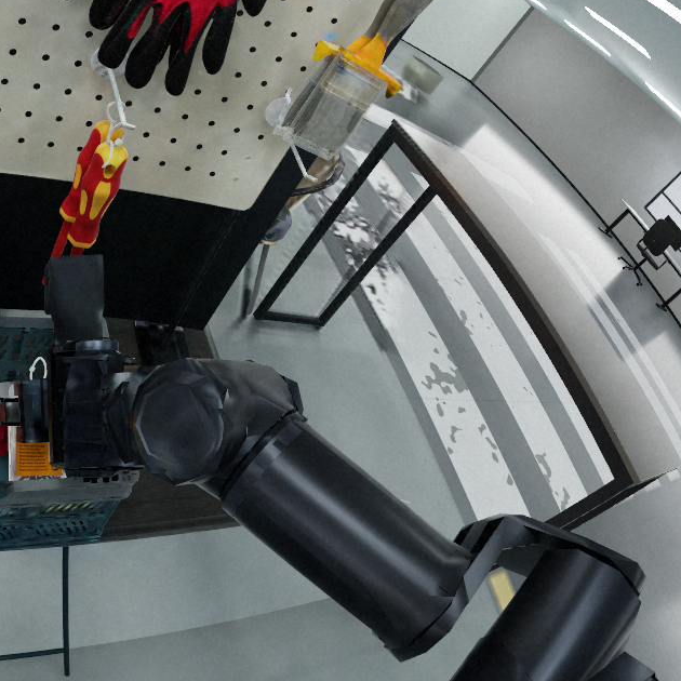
Q: Is pixel x=196, y=365 less than 10 centimeters from the camera?
A: No
Q: Which of the two, pixel x=497, y=520 or pixel x=162, y=319, is further from the camera?
A: pixel x=162, y=319
Q: What's the depth to pixel x=309, y=61 (cm)?
A: 49.4
Q: Tell me the distance from the camera to pixel x=216, y=101. (Unit: cm)
A: 49.0
Q: Is pixel x=599, y=615 in excess of 37 centimeters from the lens?
A: No
